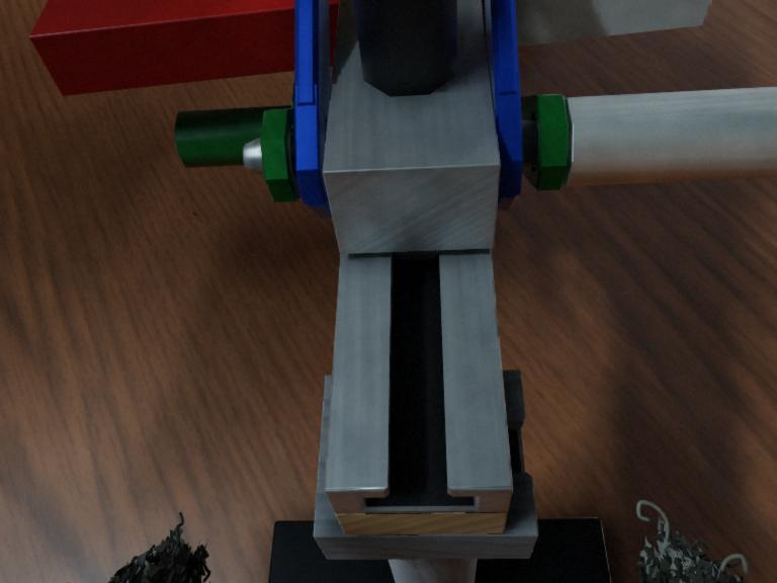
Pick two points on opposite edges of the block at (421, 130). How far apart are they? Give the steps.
Actual span ≈ 2.4 cm
Edges: (327, 130), (496, 130)
Span in the image = 496 - 327 = 169 px
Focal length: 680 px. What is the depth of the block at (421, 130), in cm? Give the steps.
Depth = focal length * actual span / span in the image = 680 * 2.4 / 169 = 9.7 cm
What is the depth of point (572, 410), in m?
0.24
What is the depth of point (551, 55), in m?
0.35
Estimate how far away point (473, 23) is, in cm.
10.9
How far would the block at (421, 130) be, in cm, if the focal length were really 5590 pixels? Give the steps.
Depth = focal length * actual span / span in the image = 5590 * 2.4 / 169 = 79.4 cm
